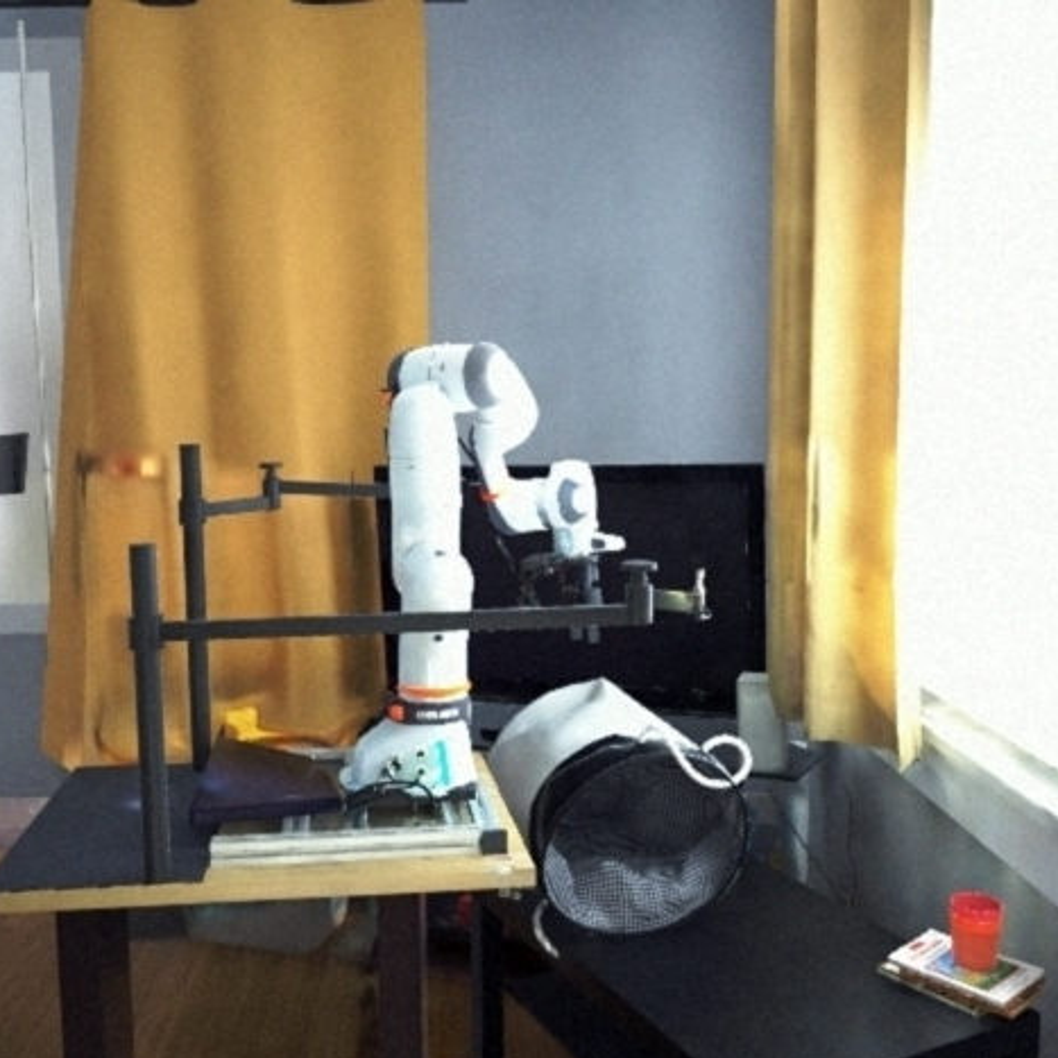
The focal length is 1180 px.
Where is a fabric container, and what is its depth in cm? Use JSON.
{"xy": [603, 805], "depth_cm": 239.8}
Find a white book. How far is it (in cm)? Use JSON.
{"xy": [934, 961], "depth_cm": 189.6}
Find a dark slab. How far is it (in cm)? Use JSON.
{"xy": [225, 789], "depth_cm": 185.5}
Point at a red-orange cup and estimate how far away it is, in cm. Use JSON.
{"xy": [970, 941], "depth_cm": 185.2}
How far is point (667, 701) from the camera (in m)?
2.913
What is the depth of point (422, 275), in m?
3.270
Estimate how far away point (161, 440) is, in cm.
322.4
